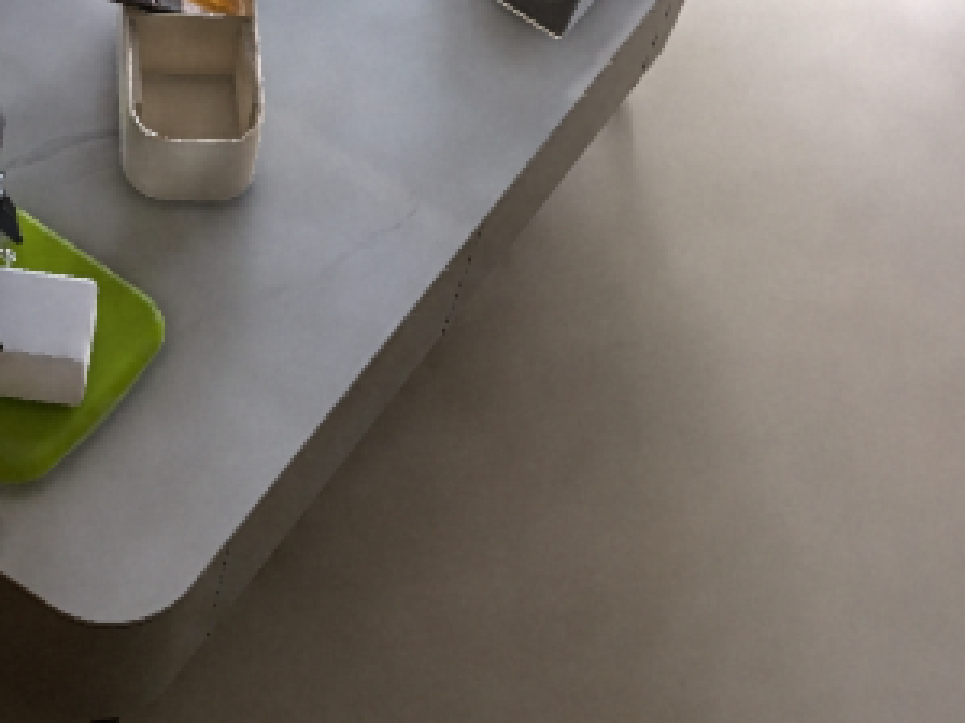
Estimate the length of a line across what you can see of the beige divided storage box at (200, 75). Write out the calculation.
Physical size ≈ 13.0 cm
Opposite edges: (119, 75), (260, 75)
Size in pixels = 260 - 119 = 141 px
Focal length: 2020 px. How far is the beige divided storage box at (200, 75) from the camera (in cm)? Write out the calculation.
Distance = focal length · physical size / size in pixels = 2020 · 13.0 / 141 = 186.2 cm
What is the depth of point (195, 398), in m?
1.815
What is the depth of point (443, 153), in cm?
200.8
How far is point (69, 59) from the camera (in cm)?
195.6
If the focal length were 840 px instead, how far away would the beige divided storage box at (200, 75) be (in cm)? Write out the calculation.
Distance = focal length · physical size / size in pixels = 840 · 13.0 / 141 = 77.4 cm
